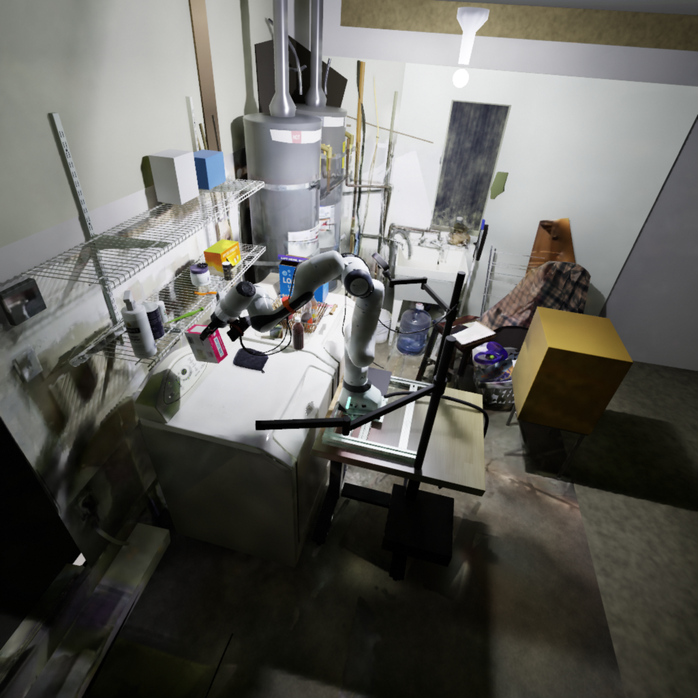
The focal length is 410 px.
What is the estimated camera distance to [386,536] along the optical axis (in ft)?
6.658

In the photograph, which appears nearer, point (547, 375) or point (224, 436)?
point (224, 436)

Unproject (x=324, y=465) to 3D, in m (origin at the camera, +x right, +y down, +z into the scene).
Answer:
(-0.145, 0.703, 2.437)

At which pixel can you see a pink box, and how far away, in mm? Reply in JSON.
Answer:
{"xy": [215, 353], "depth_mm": 1673}

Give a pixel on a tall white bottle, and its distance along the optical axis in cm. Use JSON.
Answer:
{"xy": [133, 309], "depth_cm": 145.7}

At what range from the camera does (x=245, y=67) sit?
2.570 m

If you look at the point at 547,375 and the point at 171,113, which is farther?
the point at 547,375

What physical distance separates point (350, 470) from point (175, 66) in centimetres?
241.2

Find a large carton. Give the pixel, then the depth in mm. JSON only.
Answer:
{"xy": [581, 358], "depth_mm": 2201}

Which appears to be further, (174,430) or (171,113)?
(171,113)

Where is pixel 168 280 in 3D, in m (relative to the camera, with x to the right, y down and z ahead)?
(-0.949, -0.359, 2.127)

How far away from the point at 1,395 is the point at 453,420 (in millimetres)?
1769

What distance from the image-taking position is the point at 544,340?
90.63 inches

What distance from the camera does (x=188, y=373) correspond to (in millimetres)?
1859

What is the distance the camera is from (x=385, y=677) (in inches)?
70.62

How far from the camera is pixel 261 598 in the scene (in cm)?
201.9

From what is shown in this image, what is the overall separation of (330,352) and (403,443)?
0.706 m

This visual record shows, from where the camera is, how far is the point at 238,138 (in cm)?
263.8

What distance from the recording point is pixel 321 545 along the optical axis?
225.8 cm

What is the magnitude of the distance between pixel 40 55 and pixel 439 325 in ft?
7.786
